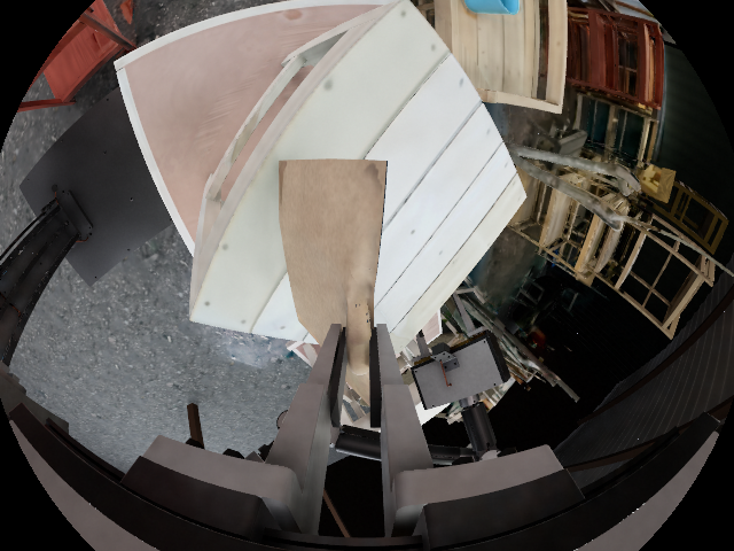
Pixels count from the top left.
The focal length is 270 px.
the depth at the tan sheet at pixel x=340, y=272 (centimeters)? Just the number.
10.8
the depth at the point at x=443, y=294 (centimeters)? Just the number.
36.3
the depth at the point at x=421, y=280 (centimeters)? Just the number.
31.6
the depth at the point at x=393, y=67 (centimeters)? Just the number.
15.1
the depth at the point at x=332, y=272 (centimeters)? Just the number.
11.9
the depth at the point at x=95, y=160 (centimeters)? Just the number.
45.2
